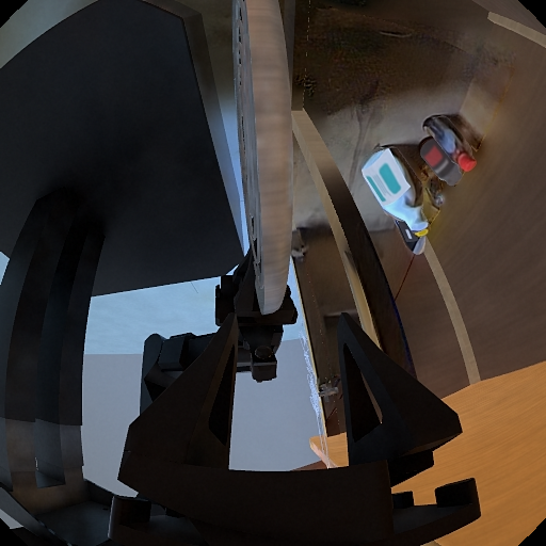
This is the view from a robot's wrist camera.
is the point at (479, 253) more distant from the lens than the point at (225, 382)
yes

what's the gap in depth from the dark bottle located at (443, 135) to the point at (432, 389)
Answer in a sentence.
With the dark bottle located at (443, 135) set to zero depth, the point at (432, 389) sits at 6.5 cm.

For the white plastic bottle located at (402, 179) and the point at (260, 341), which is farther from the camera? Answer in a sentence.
Of the white plastic bottle located at (402, 179) and the point at (260, 341), the one farther from the camera is the white plastic bottle located at (402, 179).

